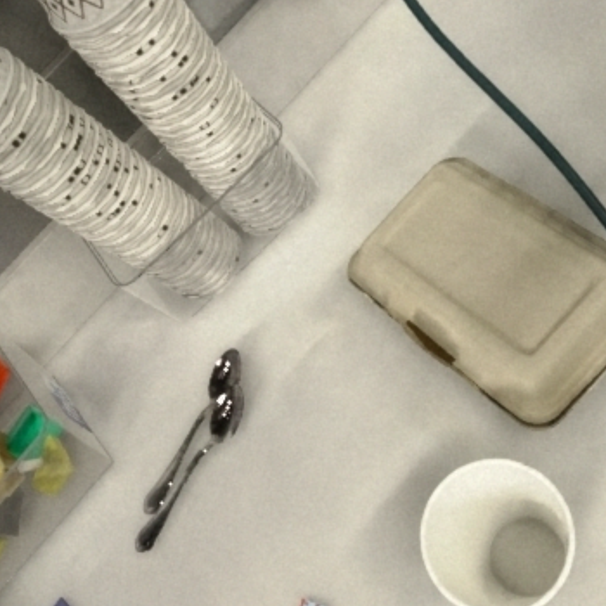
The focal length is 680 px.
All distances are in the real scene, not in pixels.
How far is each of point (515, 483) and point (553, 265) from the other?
0.162 metres

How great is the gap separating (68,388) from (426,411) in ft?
1.337

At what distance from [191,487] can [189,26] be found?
0.391 metres

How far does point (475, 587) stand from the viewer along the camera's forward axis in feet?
1.366

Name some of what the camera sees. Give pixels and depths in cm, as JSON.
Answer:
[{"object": "beige container", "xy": [483, 288], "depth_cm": 49.7}, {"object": "paper cup", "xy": [483, 511], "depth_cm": 45.2}]

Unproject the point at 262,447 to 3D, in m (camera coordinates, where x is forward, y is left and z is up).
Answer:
(0.611, 0.035, -0.131)

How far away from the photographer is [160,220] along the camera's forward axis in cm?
62.7

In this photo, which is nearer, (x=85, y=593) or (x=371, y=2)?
(x=85, y=593)

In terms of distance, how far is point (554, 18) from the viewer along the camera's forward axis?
67.3 centimetres

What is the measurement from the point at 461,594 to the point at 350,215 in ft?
1.293

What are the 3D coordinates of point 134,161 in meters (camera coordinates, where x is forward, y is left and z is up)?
(0.602, 0.142, 0.119)

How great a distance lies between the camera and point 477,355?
1.599 ft

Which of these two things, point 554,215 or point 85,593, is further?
point 85,593

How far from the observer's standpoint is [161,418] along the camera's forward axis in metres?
0.679

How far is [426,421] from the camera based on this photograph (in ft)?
1.803

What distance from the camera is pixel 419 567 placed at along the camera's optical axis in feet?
1.644

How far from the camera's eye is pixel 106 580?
625mm

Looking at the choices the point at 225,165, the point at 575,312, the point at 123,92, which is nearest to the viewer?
the point at 575,312
